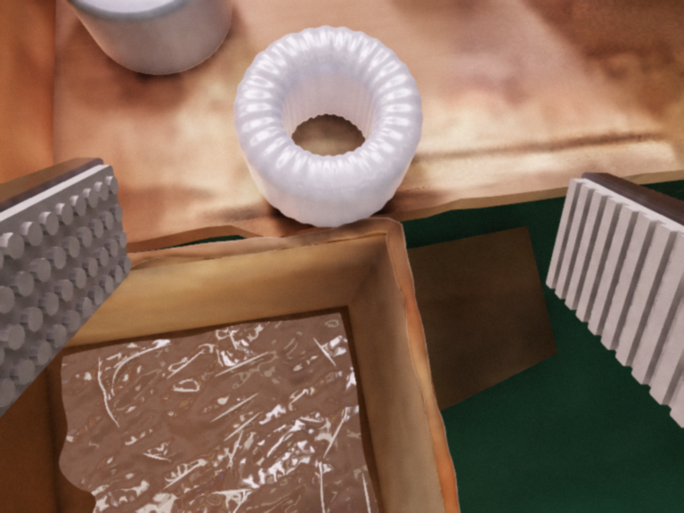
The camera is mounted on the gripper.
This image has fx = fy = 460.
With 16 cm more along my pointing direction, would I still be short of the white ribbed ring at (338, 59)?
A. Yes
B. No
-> B
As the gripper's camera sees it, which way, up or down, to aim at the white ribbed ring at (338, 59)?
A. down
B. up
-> B
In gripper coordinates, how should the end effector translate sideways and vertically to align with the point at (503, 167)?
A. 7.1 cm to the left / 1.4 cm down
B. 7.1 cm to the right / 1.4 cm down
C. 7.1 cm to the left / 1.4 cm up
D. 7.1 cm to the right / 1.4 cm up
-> B
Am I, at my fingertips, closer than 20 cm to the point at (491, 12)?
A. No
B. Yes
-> B
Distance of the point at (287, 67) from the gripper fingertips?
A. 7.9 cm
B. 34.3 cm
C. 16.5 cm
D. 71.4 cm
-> A
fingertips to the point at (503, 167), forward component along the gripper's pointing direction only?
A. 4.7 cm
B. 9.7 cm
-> B
